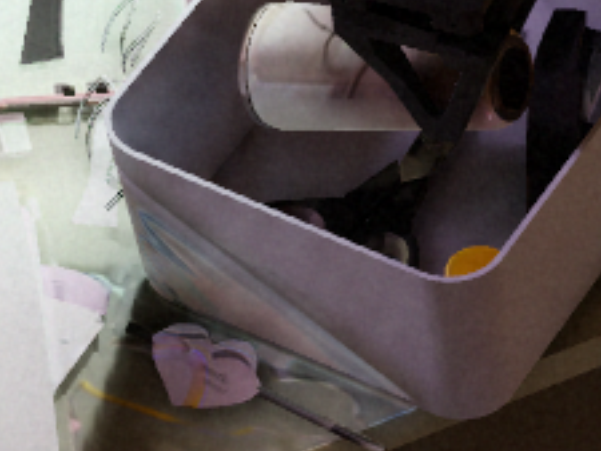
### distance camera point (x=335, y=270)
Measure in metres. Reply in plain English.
Measured from the camera, point (x=335, y=270) is 2.19 metres away.

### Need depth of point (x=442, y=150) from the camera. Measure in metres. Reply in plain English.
Relative to the camera, point (x=442, y=150) sits at a depth of 2.33 metres.

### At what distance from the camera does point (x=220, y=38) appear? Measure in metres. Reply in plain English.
Point (x=220, y=38) appears at a camera distance of 2.29 metres.

